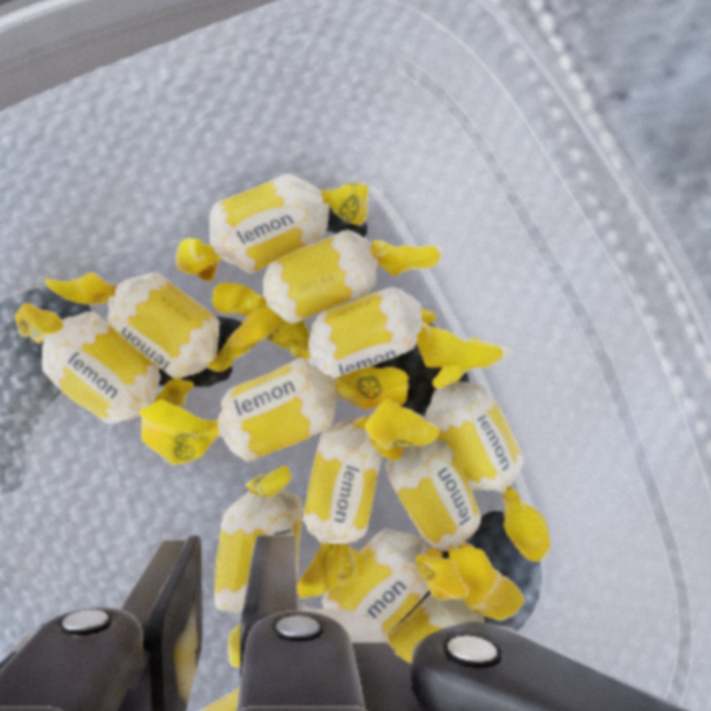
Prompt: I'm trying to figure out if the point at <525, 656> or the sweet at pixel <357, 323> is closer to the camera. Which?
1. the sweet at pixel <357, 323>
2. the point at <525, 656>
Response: 2

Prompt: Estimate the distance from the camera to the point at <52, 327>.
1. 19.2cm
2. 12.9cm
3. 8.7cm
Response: 2

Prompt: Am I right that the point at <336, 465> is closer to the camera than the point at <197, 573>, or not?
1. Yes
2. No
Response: 2

